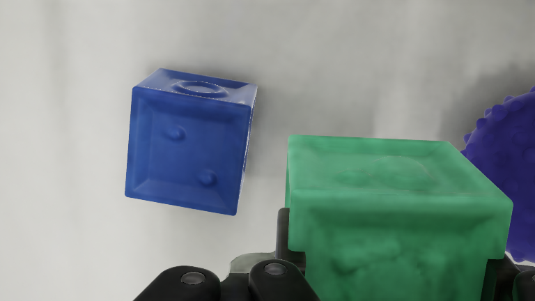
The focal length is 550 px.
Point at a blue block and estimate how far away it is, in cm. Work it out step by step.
Pixel: (185, 110)
Edges: (129, 130), (247, 150)
Size in pixels = √((247 - 129)² + (150 - 130)²) = 120 px
Actual size ≈ 5.4 cm
Depth = focal length · actual size / size in pixels = 550 · 5.4 / 120 = 24.8 cm
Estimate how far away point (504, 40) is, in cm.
28.0
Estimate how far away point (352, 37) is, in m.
0.283
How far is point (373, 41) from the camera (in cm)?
28.3
